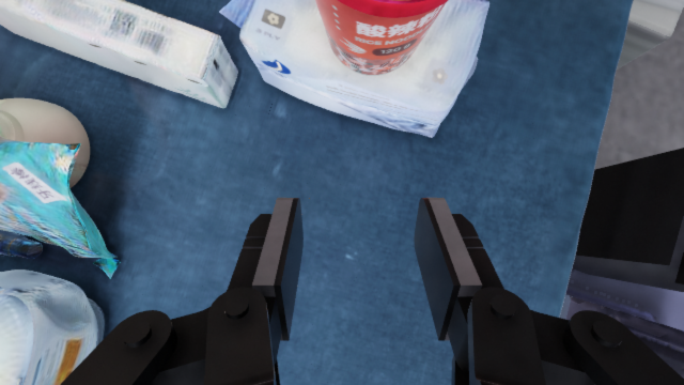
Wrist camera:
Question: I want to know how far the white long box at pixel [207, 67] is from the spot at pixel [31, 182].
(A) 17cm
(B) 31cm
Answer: A

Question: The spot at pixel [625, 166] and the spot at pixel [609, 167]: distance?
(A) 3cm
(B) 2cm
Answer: A

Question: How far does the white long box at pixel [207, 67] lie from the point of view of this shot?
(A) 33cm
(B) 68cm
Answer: A

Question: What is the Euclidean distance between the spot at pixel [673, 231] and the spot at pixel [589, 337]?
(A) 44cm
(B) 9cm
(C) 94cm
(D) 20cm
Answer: A

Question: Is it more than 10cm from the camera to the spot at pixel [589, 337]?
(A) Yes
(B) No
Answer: B

